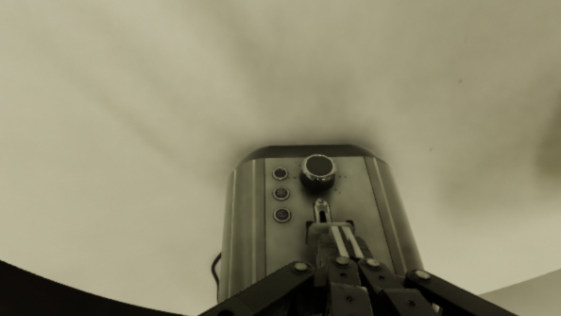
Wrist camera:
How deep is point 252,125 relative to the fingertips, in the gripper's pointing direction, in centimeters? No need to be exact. 9 cm
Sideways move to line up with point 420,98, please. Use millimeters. 73 mm to the right
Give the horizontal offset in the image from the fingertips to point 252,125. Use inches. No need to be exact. 2 in to the left
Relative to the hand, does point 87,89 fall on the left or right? Left
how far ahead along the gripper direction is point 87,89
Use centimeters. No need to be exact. 7 cm
